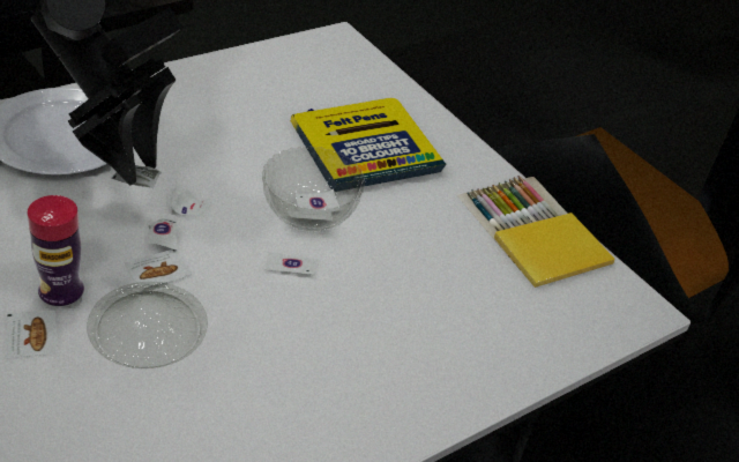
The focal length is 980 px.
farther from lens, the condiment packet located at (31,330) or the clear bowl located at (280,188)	the clear bowl
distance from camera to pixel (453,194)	1293mm
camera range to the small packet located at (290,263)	1150mm
